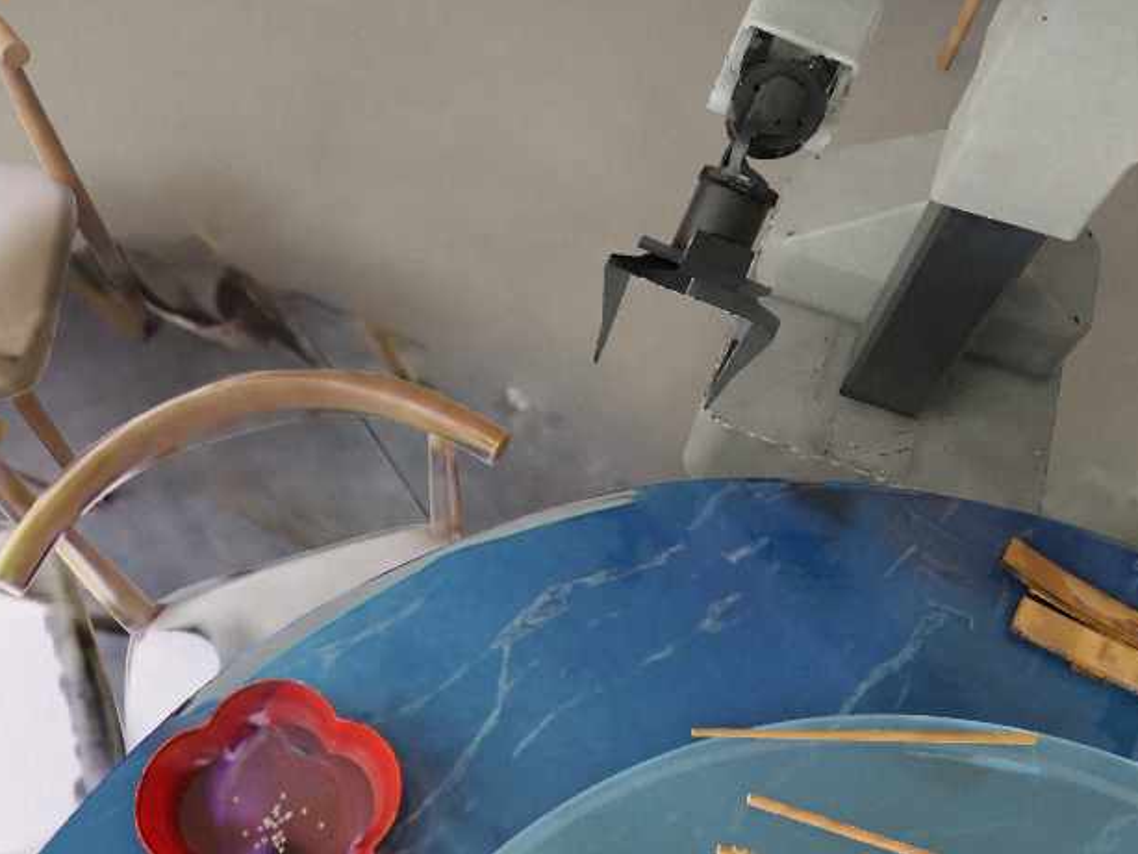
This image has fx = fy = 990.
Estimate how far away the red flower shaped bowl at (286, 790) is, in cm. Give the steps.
True span ≈ 18.2 cm
Edges: (135, 822), (398, 806)
Span in pixels = √((398 − 135)² + (822 − 806)²) = 263 px
Depth = focal length × true span / span in pixels = 990 × 18.2 / 263 = 68.5 cm
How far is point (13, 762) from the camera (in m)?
1.053
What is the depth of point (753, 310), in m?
0.727
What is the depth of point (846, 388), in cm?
150.9
